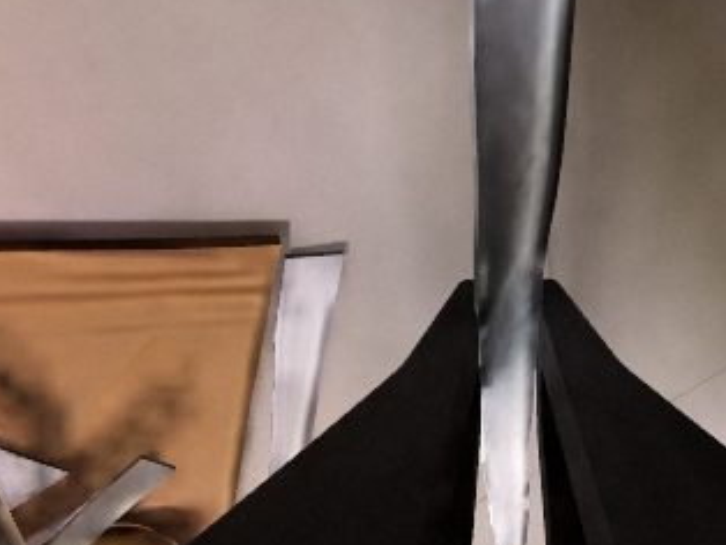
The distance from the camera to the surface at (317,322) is 175 millimetres.
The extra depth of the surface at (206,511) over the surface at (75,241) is 105 millimetres.
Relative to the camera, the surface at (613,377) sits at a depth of 77 millimetres.
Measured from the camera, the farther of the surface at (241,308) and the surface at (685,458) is the surface at (241,308).
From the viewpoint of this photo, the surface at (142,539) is 222 millimetres away.
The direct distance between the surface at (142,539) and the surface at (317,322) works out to 108 millimetres.
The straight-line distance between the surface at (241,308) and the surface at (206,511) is 112 millimetres.
